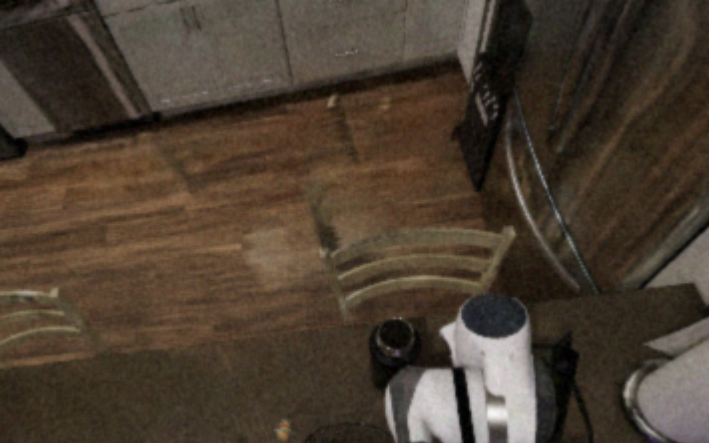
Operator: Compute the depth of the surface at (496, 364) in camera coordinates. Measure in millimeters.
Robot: About 533 mm.
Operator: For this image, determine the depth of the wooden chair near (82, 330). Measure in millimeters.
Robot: I'd estimate 1169 mm.
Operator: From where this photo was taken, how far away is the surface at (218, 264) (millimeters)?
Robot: 2203 mm from the camera.
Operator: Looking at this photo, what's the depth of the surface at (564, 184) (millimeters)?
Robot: Depth: 1420 mm.
